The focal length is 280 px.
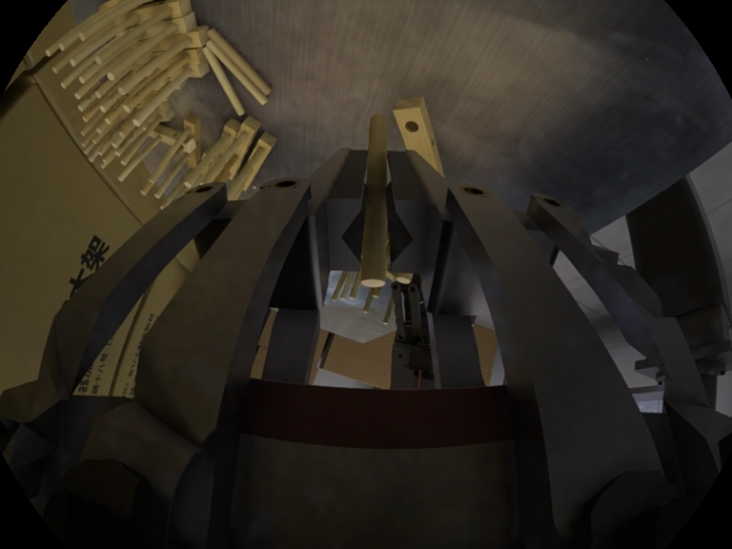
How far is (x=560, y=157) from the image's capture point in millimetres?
195

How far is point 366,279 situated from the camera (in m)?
0.100

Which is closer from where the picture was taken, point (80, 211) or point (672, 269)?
point (672, 269)

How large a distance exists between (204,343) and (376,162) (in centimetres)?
11.6

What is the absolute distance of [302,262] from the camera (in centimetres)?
5.3

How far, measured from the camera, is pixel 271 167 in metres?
0.347

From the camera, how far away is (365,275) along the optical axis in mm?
101

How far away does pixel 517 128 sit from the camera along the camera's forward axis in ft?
0.625

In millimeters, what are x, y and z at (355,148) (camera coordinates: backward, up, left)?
(-278, 135, 12)

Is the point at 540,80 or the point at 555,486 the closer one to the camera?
the point at 555,486

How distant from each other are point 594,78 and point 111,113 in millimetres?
421

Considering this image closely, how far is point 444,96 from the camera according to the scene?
0.626 ft

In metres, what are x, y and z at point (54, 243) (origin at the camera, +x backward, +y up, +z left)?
(-0.270, 0.055, 0.553)

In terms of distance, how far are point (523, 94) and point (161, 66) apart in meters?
0.359

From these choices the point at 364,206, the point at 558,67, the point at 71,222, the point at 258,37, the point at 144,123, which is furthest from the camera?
the point at 71,222

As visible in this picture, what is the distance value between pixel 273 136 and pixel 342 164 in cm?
26.3

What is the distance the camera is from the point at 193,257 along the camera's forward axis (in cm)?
86.1
